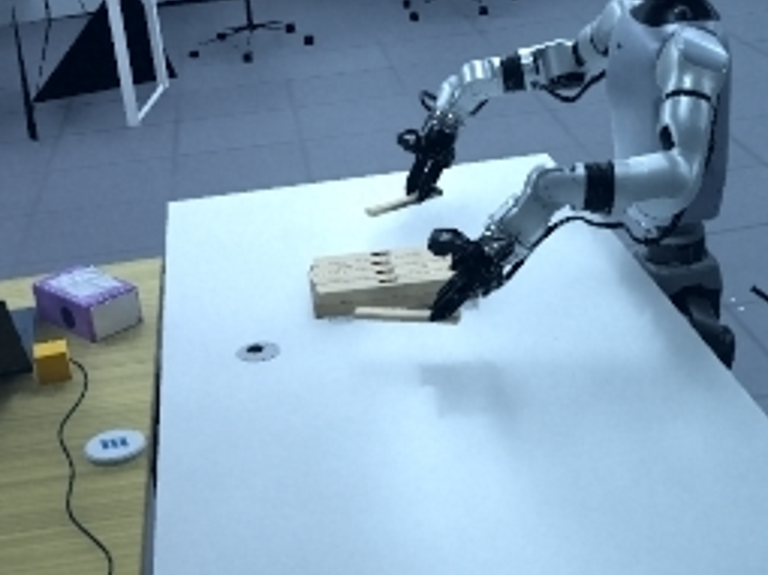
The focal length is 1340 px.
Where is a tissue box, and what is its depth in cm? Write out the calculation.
Pixel: (55, 308)
Edge pixels: (33, 284), (141, 323)
Apparent size = √((141 − 33)² + (323 − 284)²) = 115 px
Real size ≈ 17.0 cm
Depth = focal length × real size ÷ apparent size = 1340 × 17.0 ÷ 115 = 198.1 cm
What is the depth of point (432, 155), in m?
2.169
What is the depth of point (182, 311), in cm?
196.9
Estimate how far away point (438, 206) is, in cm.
227.8
